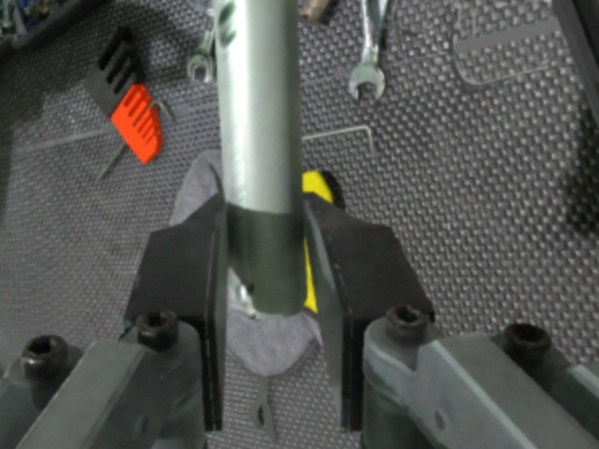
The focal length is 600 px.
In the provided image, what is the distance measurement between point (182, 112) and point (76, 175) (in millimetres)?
144

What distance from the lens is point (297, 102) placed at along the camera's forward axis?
0.395ft

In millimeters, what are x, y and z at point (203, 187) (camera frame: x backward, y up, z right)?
(-413, 27, -68)

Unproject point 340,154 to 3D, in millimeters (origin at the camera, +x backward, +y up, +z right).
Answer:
(-355, 42, 24)

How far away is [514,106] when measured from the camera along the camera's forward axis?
0.972ft

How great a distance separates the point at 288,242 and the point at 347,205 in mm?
236

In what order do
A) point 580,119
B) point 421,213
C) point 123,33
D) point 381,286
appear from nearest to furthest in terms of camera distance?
point 381,286, point 580,119, point 421,213, point 123,33

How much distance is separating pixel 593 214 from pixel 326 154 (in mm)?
144

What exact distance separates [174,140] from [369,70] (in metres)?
0.167

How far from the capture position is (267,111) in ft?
0.381

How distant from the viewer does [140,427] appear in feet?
0.203

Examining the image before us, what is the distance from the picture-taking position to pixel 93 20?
0.449m

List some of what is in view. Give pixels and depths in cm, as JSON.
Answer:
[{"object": "combination wrench", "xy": [360, 75], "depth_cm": 33.1}, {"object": "grey tube socket", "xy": [256, 211], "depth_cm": 12.3}]

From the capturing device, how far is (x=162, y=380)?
0.068m

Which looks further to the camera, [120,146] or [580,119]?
[120,146]

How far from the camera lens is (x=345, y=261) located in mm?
95

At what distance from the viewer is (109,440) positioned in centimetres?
5.5
